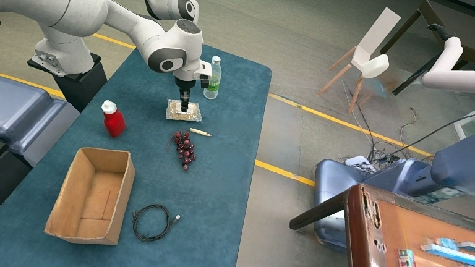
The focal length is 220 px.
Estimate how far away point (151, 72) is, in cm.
106.8
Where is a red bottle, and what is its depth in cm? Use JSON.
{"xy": [111, 120], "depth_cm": 76.9}
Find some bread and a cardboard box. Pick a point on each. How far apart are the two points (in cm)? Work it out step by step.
Bread: at (194, 111), depth ≈ 94.5 cm
Cardboard box: at (79, 209), depth ≈ 67.0 cm
Gap in the image plane ≈ 43.2 cm
Depth gap = 94.5 - 67.0 = 27.5 cm
Distance = √(gap in the image plane² + depth gap²) = √(43.2² + 27.5²) = 51.2 cm
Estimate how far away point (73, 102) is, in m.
1.104
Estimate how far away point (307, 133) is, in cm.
210.6
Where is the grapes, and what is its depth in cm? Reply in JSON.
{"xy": [180, 144], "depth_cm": 85.0}
